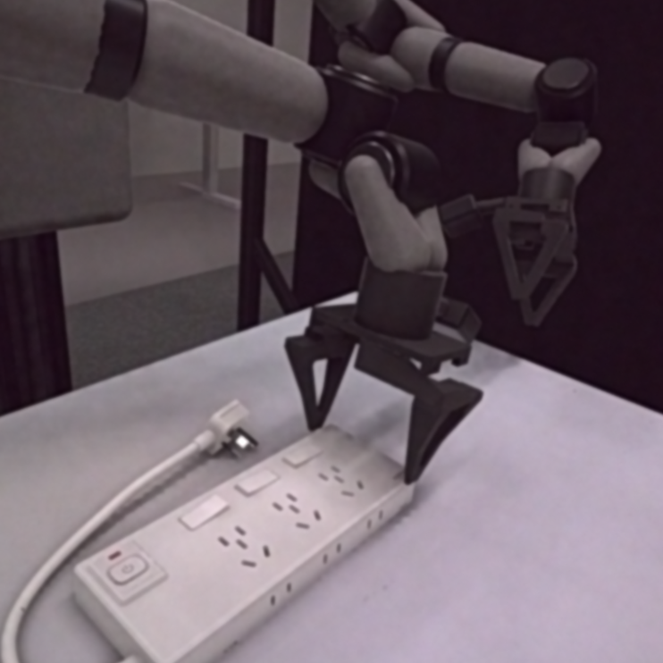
(1) is the camera less than 20 centimetres away from the white power strip at pixel (319,511)
Solution: No
(2) is the camera less than 80 centimetres away from the point at (547,651)
Solution: Yes
(3) is the camera less than 40 centimetres away from the point at (147,624)
Solution: Yes
